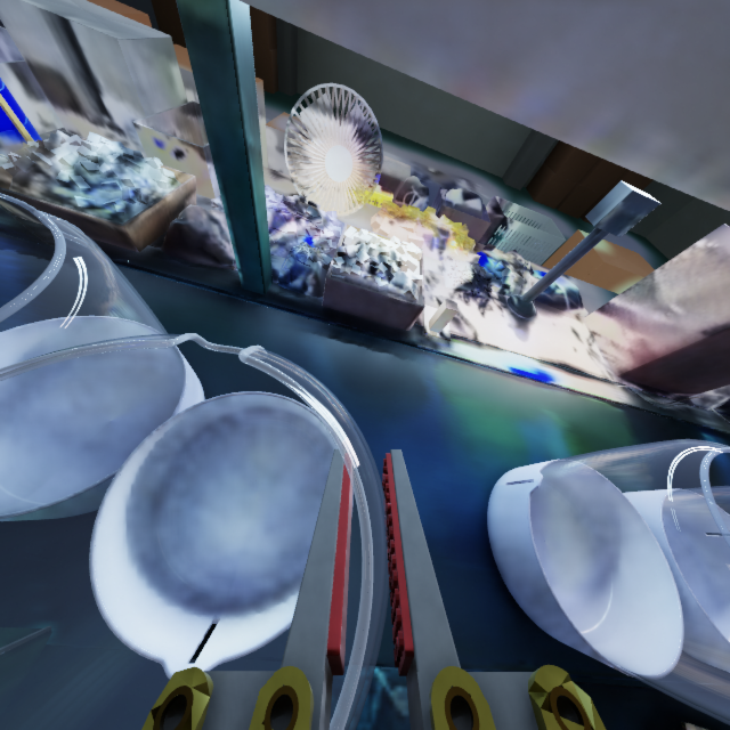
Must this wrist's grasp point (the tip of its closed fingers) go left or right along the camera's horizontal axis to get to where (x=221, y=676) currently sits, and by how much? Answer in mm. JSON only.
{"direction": "left", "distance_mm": 31}

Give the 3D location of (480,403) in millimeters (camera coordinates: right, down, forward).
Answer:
(198, 65, 397)

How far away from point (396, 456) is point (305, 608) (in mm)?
54

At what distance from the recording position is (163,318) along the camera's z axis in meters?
0.328

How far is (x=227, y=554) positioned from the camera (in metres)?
0.213

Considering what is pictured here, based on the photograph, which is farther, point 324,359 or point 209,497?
point 324,359

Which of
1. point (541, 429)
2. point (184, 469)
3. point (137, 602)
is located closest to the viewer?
point (137, 602)

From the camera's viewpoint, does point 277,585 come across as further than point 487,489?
No

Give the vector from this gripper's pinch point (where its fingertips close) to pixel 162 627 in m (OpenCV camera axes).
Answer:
(-0.138, 0.129, 0.053)

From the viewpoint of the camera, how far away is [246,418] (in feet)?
0.842

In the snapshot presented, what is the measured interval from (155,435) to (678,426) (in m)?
0.910

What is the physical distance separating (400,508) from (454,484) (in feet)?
0.920

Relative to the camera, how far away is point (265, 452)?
0.251 meters

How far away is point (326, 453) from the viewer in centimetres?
26.0

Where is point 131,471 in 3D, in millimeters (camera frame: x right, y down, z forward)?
(-179, 82, 178)

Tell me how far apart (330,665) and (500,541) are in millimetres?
289

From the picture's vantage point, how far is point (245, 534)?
0.727 ft

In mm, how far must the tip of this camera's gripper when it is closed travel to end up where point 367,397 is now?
243

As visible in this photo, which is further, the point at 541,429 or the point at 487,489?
the point at 541,429

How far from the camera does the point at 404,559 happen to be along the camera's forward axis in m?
0.067

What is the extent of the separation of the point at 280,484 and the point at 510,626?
0.950ft

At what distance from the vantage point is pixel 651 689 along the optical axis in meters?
0.252

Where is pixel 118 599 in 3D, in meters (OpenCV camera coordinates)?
(-0.161, 0.153, 0.151)

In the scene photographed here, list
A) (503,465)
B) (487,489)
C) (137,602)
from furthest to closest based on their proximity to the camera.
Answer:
(503,465), (487,489), (137,602)

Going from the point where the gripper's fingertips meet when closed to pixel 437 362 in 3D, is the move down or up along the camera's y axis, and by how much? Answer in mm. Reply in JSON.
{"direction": "up", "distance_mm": 54}

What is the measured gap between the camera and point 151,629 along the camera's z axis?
0.499 feet

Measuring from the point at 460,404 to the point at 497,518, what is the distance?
16.0 centimetres
